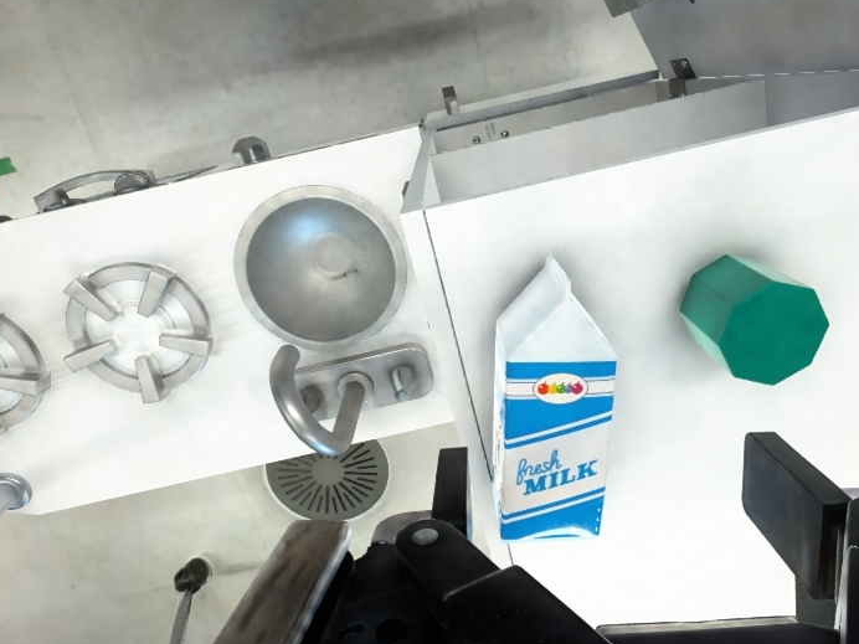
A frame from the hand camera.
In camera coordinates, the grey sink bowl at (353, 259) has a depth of 69.6 cm.
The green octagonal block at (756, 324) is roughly 5.2 cm across.
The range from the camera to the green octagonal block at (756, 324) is 22.4 cm.
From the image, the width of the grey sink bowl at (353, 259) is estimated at 16.4 cm.
